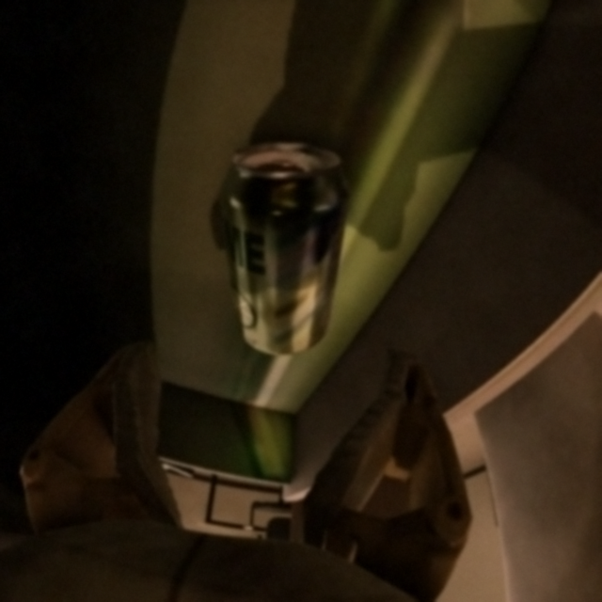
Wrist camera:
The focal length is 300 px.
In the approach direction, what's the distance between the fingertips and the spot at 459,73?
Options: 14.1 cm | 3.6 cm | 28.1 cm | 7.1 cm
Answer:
3.6 cm
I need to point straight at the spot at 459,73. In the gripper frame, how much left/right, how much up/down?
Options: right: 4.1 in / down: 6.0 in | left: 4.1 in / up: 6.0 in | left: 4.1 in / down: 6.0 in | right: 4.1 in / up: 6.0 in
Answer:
right: 4.1 in / up: 6.0 in
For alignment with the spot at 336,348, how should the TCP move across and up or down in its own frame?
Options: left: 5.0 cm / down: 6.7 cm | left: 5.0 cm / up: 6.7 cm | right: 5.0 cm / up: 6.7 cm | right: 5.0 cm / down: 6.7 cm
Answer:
right: 5.0 cm / down: 6.7 cm
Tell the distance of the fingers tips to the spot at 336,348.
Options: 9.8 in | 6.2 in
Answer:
6.2 in
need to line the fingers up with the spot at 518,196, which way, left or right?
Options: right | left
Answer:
right
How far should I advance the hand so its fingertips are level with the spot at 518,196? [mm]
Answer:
6 mm.
